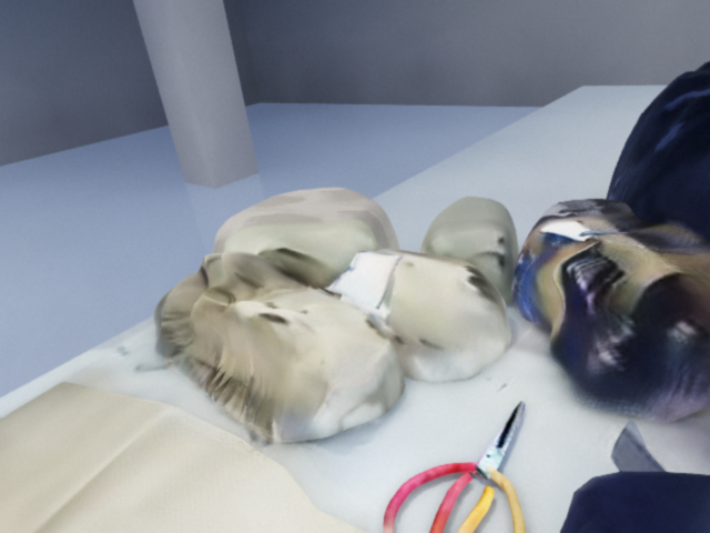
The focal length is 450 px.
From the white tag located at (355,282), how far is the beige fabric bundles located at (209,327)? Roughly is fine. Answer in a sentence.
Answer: The estimated distance from the beige fabric bundles located at (209,327) to the white tag located at (355,282) is 19 cm.
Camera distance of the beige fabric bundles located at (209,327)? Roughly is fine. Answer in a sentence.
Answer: The z-distance from the camera to the beige fabric bundles located at (209,327) is 55 cm.
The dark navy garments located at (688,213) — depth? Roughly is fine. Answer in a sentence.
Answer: The dark navy garments located at (688,213) lie at roughly 58 cm from the camera.
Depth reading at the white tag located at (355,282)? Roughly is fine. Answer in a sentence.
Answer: Looking through the camera, the white tag located at (355,282) is about 57 cm away.
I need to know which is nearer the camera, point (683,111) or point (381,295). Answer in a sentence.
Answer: Between point (683,111) and point (381,295), the one closer to the camera is point (381,295).
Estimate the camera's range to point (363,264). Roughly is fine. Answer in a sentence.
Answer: The distance between the camera and point (363,264) comes out to 59 cm.
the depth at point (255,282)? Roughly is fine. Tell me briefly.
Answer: The distance from the camera to point (255,282) is 56 cm.
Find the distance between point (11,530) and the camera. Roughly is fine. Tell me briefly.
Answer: The camera sees point (11,530) at a depth of 41 cm.
